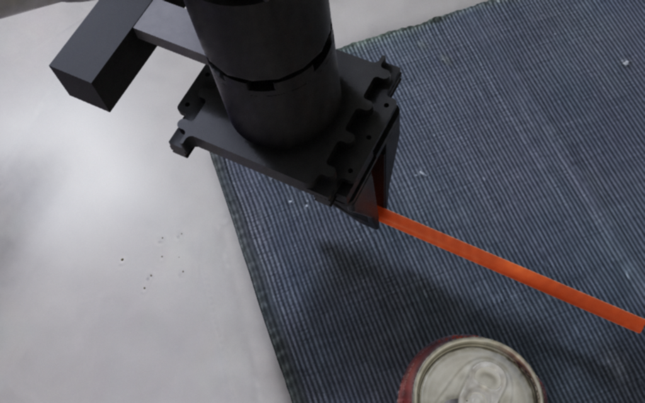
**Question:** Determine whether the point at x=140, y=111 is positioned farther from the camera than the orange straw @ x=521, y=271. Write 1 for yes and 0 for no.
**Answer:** 1

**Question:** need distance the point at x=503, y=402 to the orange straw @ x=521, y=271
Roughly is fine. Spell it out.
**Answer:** Four inches

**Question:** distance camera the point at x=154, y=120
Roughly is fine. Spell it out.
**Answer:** Twenty-two inches

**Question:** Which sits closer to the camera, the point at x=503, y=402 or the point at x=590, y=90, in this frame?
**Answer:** The point at x=503, y=402

